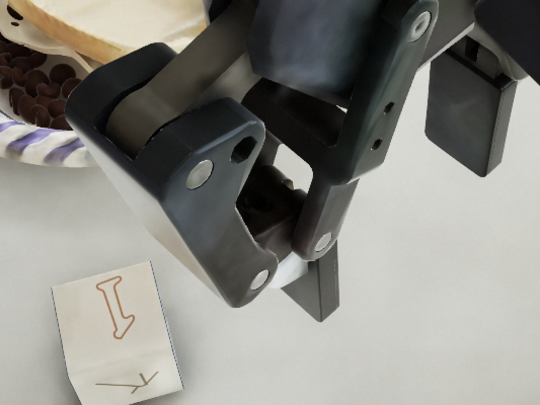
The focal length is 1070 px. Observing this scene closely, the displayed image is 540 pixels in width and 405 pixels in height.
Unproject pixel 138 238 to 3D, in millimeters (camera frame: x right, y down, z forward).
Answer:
(-44, 12, 355)

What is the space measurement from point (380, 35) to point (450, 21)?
30 mm

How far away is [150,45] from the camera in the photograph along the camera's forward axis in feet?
0.614

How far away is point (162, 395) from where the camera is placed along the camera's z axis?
1.066ft

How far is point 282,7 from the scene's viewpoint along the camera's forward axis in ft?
0.559

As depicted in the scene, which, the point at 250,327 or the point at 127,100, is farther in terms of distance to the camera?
the point at 250,327

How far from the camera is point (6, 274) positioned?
351mm

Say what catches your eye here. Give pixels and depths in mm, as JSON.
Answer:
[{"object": "brown bean", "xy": [24, 99], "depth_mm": 377}, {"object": "letter cube", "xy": [90, 317], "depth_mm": 306}]

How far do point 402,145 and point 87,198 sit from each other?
110 mm

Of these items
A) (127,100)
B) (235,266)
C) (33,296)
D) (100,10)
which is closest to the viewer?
(127,100)

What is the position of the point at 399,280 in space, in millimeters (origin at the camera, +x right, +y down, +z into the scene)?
(41, 25, 341)

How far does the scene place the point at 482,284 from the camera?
1.111 feet

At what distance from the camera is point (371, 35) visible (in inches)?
7.53

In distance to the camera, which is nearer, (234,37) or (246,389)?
(234,37)

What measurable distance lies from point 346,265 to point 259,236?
0.429ft

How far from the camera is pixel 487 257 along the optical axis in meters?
0.344

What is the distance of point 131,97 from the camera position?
0.177 m

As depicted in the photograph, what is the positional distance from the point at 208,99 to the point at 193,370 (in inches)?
6.53
